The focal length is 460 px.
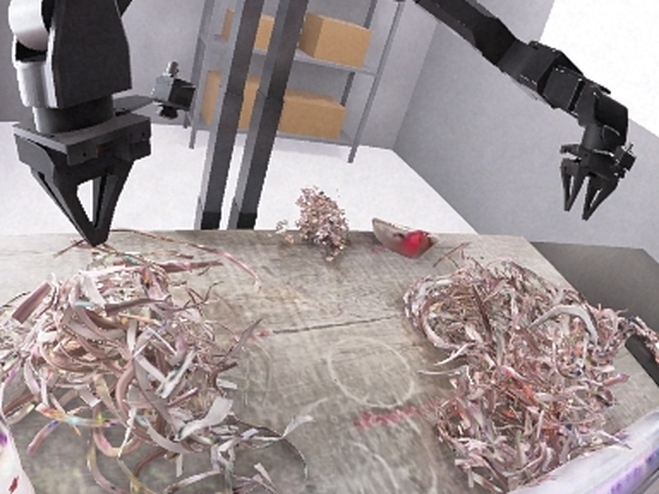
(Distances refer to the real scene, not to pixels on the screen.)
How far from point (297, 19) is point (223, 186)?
429 mm

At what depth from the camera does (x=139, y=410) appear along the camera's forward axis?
1.349 ft

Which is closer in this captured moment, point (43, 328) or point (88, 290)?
point (88, 290)

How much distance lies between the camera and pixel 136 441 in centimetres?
33.9

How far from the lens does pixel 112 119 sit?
278mm

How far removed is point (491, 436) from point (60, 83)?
0.502m

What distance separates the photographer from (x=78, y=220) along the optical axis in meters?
0.296

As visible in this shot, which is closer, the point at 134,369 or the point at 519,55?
the point at 134,369

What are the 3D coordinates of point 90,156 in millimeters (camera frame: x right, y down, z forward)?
(-143, -57, 248)

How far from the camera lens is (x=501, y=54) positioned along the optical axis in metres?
0.913

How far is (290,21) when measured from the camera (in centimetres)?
90.1

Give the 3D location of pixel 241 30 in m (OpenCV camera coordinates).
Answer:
(-0.172, -0.455, 0.874)

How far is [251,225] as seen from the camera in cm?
117.8

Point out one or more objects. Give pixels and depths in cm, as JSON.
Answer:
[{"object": "drinking bottle", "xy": [6, 493], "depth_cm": 23.5}]

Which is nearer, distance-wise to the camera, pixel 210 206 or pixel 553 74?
pixel 553 74

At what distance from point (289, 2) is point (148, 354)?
2.652ft

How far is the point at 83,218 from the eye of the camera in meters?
0.300

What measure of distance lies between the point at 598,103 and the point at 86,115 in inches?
27.88
